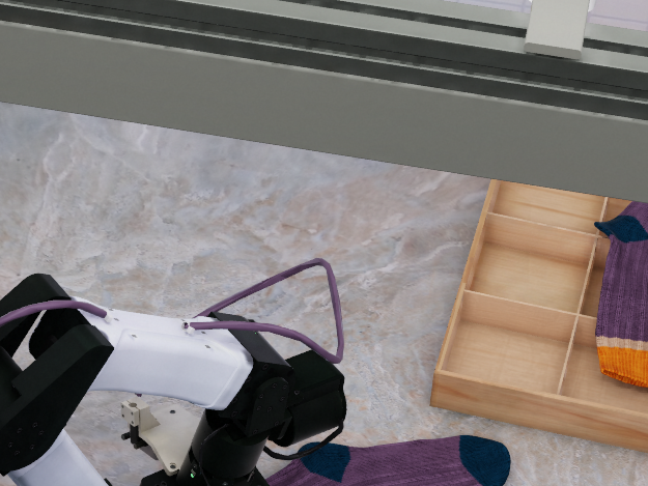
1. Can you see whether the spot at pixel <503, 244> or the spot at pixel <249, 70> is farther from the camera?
The spot at pixel <503, 244>
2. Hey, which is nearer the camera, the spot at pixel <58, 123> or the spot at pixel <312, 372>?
The spot at pixel <312, 372>
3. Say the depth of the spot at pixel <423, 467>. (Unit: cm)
278 centimetres
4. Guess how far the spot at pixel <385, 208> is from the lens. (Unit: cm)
302 centimetres
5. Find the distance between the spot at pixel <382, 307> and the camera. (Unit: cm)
293 centimetres
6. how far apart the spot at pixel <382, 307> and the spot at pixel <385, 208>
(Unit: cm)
14 centimetres
